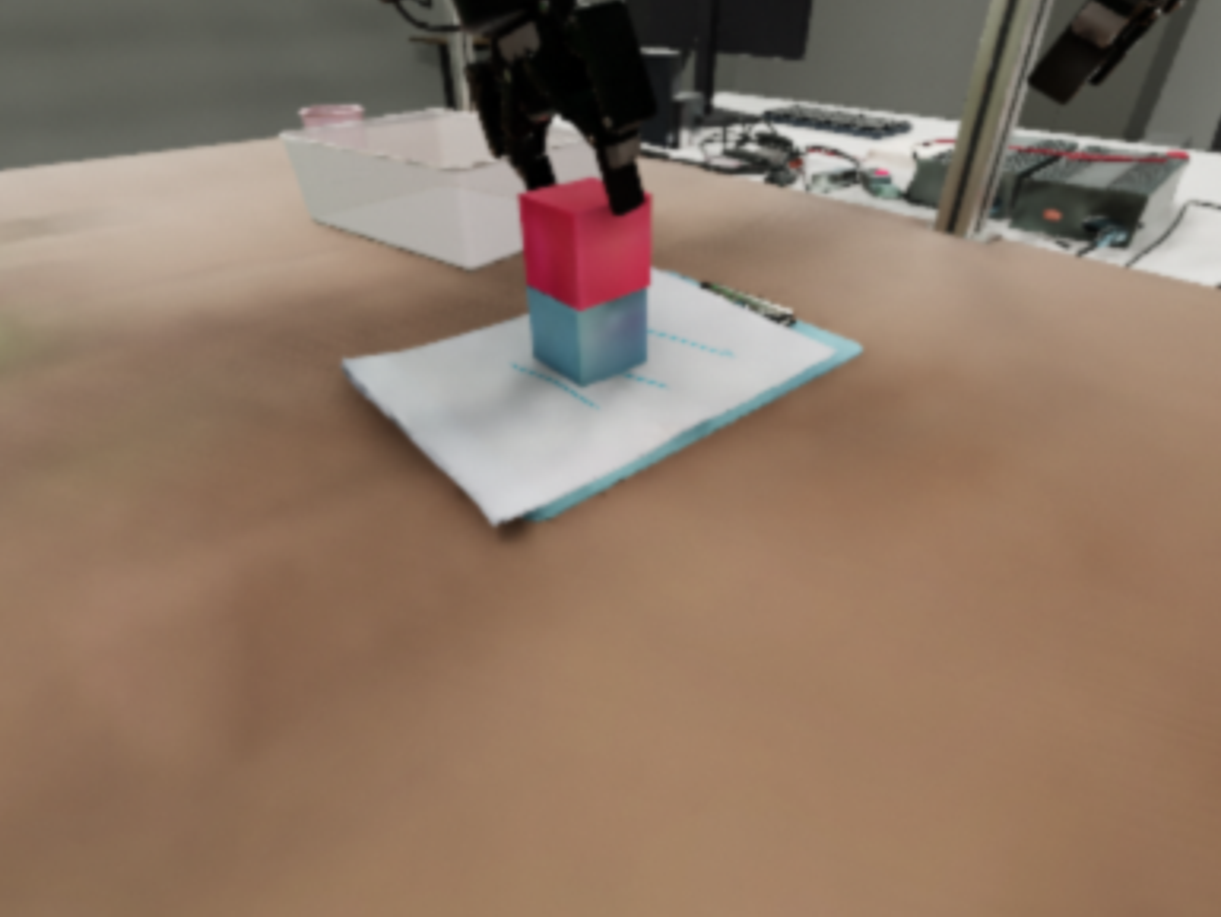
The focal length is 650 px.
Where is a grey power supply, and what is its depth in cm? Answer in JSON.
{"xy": [1124, 201], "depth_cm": 68.4}
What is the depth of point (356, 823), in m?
0.218
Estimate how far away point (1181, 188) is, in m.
0.913
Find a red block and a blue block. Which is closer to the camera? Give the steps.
Red block: at (607, 255), depth: about 40.5 cm
Blue block: at (623, 337), depth: about 44.9 cm
Depths: 40.5 < 44.9
Closer to the camera: red block
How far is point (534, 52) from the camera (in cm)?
36.0
